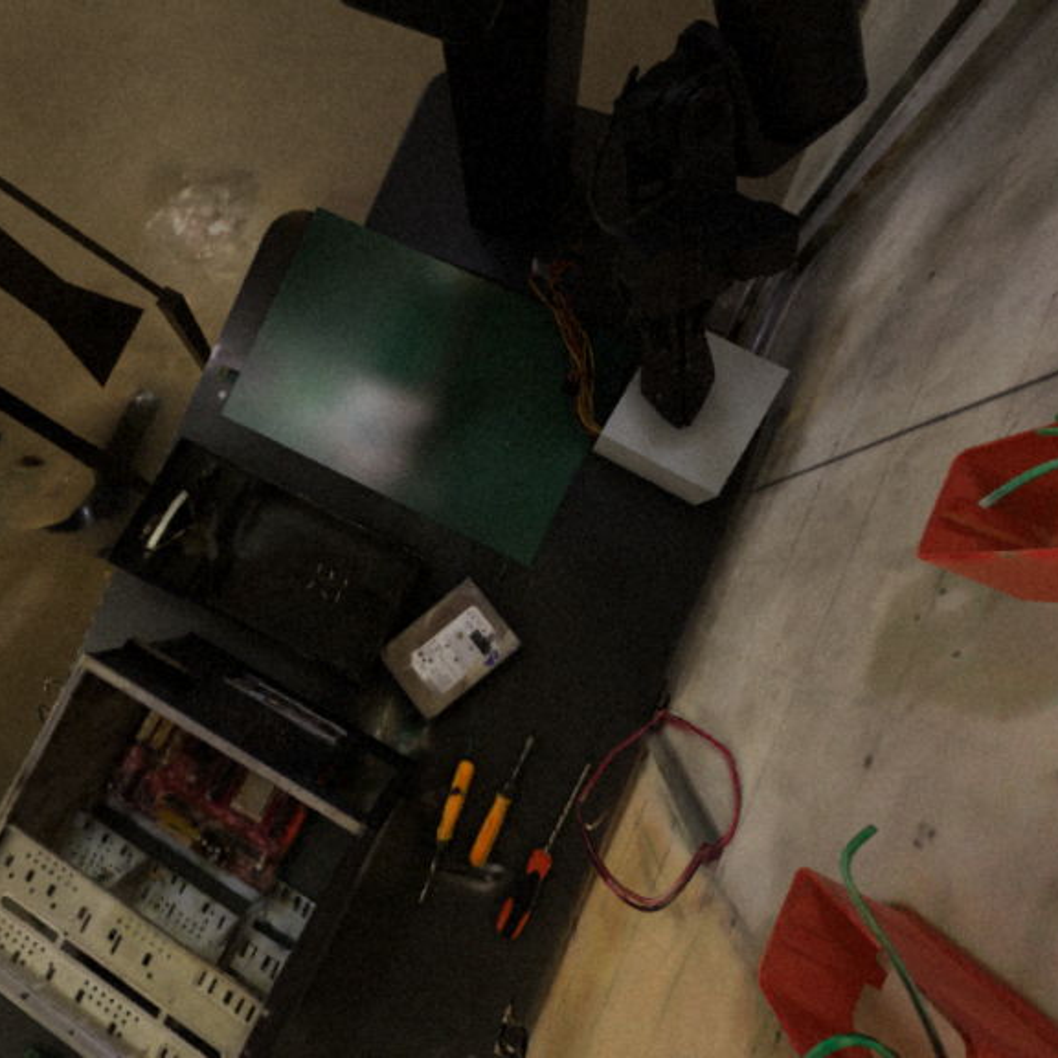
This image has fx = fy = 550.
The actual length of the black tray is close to 337 mm.
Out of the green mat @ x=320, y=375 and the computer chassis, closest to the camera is the computer chassis.
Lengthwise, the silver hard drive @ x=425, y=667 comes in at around 139 mm.
